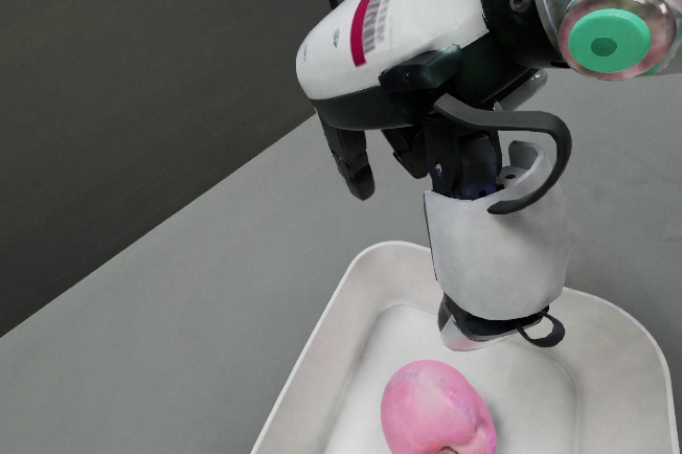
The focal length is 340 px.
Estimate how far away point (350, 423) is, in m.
0.29
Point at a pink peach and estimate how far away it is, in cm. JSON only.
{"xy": [438, 431], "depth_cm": 21.3}
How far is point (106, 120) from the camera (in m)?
0.99
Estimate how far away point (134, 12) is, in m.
0.91
